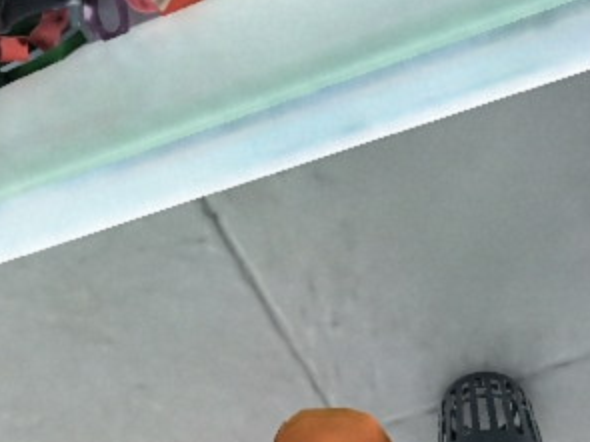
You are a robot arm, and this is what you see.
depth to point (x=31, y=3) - 39.5 cm
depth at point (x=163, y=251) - 50.0 cm
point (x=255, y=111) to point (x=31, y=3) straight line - 30.0 cm
